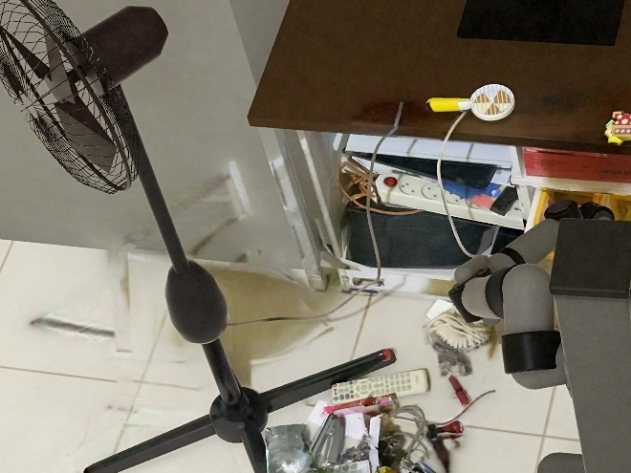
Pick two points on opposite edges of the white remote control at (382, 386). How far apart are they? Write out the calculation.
True size ≈ 19.7 cm
Edges: (332, 394), (427, 380)
Size in the image = √((427 − 332)² + (394 − 380)²) = 96 px
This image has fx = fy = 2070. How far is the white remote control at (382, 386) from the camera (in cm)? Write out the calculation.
Depth = focal length × true size ÷ size in the image = 2070 × 19.7 ÷ 96 = 424.8 cm
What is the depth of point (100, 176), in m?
3.64
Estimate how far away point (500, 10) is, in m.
4.08
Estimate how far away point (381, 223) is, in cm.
431.6
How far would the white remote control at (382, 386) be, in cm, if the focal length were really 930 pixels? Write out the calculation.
Depth = focal length × true size ÷ size in the image = 930 × 19.7 ÷ 96 = 190.8 cm
